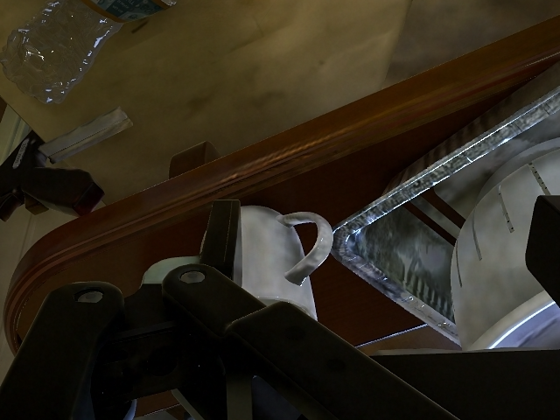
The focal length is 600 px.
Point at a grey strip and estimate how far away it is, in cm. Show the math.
Pixel: (121, 121)
Endpoints: (80, 126), (90, 146)
Size in the image = √((90 − 80)² + (146 − 126)²) = 22 px
Real size ≈ 2.3 cm
Distance from the camera = focal length × real size / size in the image = 600 × 2.3 / 22 = 62.7 cm
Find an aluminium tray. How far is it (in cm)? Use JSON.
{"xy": [378, 243], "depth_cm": 45.4}
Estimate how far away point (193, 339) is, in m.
0.111
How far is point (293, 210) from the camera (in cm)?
47.3
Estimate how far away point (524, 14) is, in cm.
54.7
